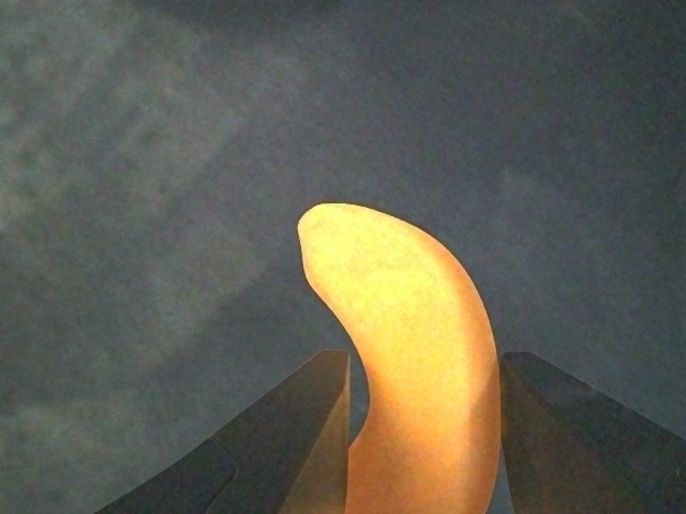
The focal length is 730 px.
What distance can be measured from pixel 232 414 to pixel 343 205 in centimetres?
8.8

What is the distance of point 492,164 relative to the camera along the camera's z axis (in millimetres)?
181

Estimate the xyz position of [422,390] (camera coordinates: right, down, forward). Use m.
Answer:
(0.011, 0.018, 0.098)

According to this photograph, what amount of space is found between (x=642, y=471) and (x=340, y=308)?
5.1cm

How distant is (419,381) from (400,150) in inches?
3.73

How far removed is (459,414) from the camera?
0.09m

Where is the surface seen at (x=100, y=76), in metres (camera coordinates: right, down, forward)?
(-0.062, -0.046, 0.187)

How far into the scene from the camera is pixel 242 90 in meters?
0.19

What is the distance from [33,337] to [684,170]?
0.17 m

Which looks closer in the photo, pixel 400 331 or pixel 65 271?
pixel 400 331

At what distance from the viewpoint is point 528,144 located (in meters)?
0.18

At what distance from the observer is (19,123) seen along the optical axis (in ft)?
0.61

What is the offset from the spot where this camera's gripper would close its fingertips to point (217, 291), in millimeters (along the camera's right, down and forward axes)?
(-41, -10, 74)

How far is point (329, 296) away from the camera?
4.27 inches

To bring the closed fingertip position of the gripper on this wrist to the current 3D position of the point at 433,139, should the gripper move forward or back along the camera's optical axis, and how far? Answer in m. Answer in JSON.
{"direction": "forward", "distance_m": 0.075}

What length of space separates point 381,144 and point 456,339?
0.314ft

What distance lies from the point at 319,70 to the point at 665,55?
8.6cm

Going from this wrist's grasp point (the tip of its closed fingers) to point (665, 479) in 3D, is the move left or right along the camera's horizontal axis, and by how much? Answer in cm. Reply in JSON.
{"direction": "right", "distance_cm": 1.8}

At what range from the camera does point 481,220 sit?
0.591ft

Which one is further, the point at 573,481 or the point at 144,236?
the point at 144,236

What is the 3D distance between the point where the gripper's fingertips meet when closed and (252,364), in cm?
7.9

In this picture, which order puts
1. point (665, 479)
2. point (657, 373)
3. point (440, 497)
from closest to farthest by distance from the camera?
1. point (665, 479)
2. point (440, 497)
3. point (657, 373)

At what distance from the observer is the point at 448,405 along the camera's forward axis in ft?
0.31

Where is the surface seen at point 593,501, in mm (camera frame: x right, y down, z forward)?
(24, 23, 70)

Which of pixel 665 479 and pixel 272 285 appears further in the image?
pixel 272 285

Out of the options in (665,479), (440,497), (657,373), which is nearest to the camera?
(665,479)

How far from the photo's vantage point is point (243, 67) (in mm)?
186
